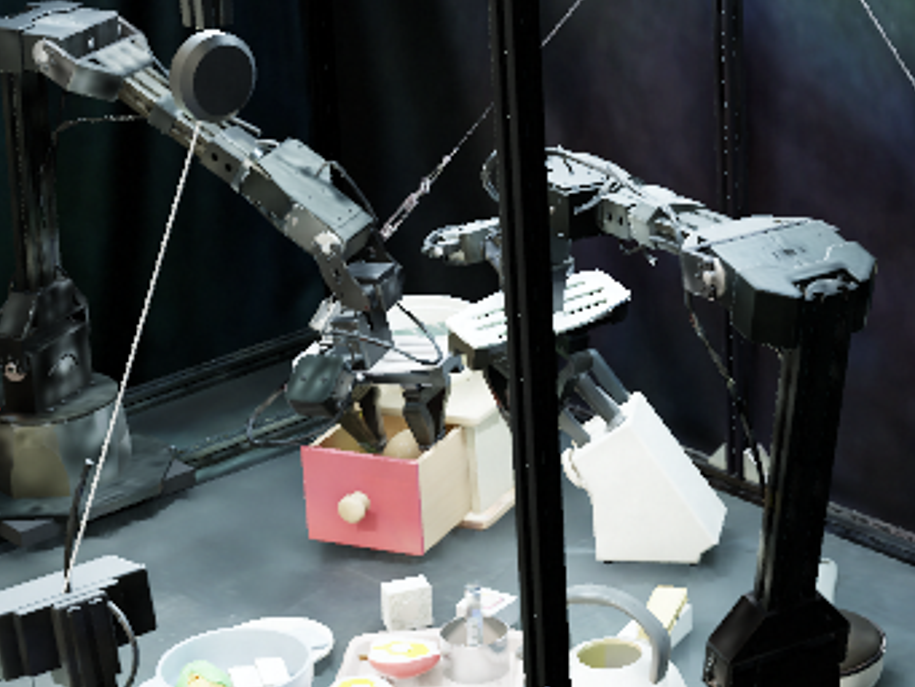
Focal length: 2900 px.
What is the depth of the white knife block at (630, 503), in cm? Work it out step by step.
Physical span ≈ 10.3 cm
Endpoints: (596, 529), (689, 461)
Span in the image = sqrt((689 - 596)^2 + (529 - 461)^2) = 115 px
Depth = focal length * physical span / span in the image = 2900 * 10.3 / 115 = 259.7 cm
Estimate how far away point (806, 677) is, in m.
2.03
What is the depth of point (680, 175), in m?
2.66
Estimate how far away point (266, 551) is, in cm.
258.3
